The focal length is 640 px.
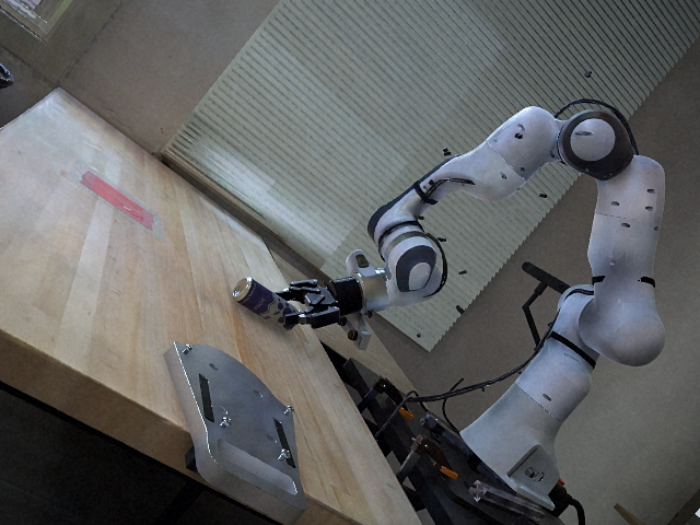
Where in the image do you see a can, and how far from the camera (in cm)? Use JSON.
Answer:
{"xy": [256, 303], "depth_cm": 120.6}

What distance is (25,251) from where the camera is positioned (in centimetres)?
74.3

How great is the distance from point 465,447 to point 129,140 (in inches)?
52.64

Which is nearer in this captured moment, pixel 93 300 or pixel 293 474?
pixel 293 474

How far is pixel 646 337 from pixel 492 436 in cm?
31.4

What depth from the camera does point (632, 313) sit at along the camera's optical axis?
1.063 metres

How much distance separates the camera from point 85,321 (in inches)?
27.52

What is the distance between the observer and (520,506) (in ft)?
3.774

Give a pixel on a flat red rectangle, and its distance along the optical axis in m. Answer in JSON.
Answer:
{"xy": [107, 197], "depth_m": 1.199}

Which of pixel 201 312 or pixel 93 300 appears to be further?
pixel 201 312

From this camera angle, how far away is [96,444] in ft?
6.173

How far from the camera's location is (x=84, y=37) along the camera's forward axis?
183.7 cm

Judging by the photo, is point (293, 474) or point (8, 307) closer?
point (8, 307)

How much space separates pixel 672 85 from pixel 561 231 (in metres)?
0.681

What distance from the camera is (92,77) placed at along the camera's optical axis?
1884mm

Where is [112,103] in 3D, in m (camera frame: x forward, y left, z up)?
(1.921, 0.711, 0.476)

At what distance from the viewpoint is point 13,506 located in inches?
57.42

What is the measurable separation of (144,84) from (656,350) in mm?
1574

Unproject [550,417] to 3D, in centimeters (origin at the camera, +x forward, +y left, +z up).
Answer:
(113.6, -35.5, -27.3)
